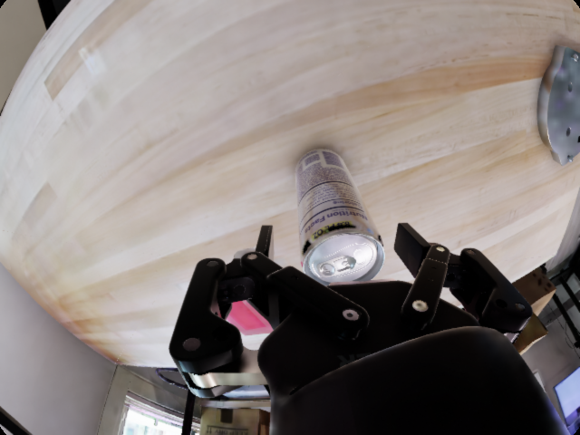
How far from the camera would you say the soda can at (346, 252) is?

139 mm.

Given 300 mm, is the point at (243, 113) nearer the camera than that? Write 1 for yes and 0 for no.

1

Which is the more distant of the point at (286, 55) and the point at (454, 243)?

The point at (454, 243).

